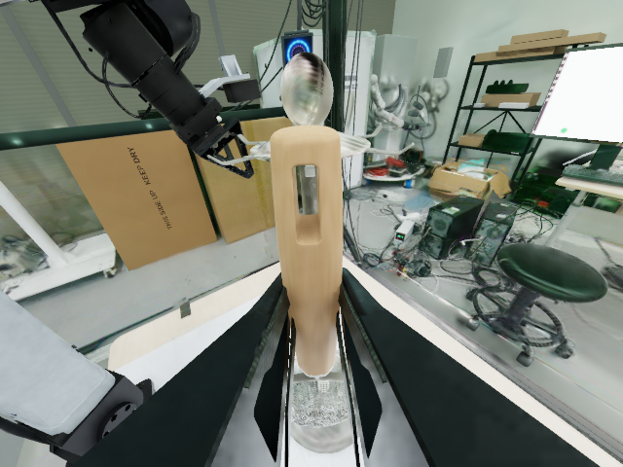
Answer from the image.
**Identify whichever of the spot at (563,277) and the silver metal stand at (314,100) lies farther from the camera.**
spot at (563,277)

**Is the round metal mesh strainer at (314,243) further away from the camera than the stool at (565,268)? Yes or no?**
No

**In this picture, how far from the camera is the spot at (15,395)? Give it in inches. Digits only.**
7.0

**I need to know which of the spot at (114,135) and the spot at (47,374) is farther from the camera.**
spot at (114,135)

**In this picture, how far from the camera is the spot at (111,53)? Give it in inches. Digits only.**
9.0

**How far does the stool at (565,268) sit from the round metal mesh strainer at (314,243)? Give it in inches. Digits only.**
49.0

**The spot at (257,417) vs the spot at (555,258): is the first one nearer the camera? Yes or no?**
Yes

